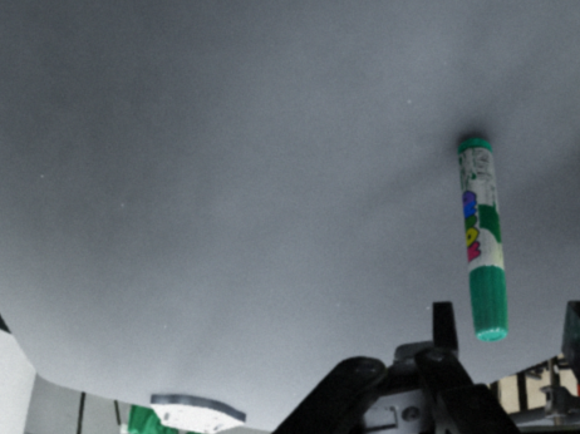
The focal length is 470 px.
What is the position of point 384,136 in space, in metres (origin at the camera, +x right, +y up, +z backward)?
(0.052, 0.047, -0.262)

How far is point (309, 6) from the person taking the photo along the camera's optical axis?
0.675 ft

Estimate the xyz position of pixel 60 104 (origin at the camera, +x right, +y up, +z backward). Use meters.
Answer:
(-0.148, 0.073, -0.274)

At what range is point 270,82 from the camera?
24.5 centimetres

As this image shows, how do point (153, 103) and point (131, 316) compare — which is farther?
point (131, 316)

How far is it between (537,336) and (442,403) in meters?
0.435

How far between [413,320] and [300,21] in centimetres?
32.7

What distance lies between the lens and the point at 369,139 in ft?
0.875

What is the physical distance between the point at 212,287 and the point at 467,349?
29.1cm

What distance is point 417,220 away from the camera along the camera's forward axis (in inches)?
12.54

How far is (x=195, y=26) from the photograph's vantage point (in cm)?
22.3

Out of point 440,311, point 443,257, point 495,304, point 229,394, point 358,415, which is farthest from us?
point 229,394

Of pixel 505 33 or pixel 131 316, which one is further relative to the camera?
pixel 131 316

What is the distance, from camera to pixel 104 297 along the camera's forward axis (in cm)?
49.6

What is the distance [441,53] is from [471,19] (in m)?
0.024

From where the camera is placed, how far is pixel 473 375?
0.563m

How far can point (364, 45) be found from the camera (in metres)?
0.217
